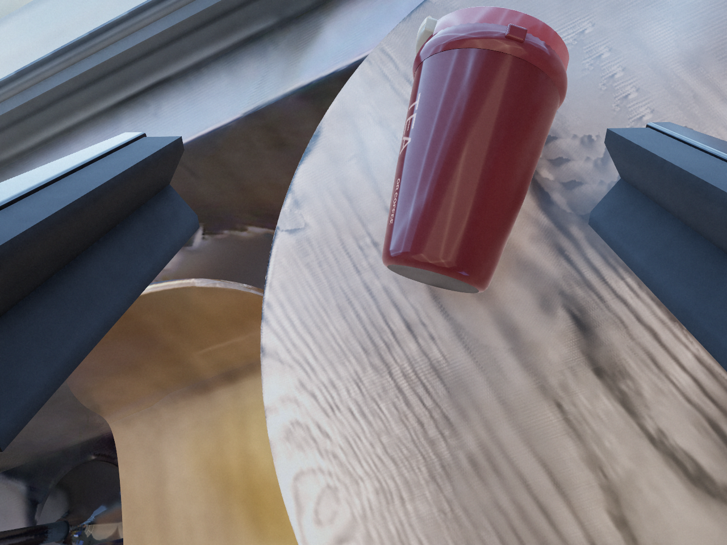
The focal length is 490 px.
In camera coordinates, the red cup located at 476,121 has a depth of 9.6 inches.
As the crow flies, pixel 58,193 to the red cup located at 476,121 is 8.4 inches.
Weighing pixel 664,160 against pixel 82,478 for camera distance, the nearer is pixel 664,160.
The Euclidean distance from pixel 34,302 to pixel 664,160 measures 3.5 inches.
The depth at pixel 138,387 is 25.4 inches.
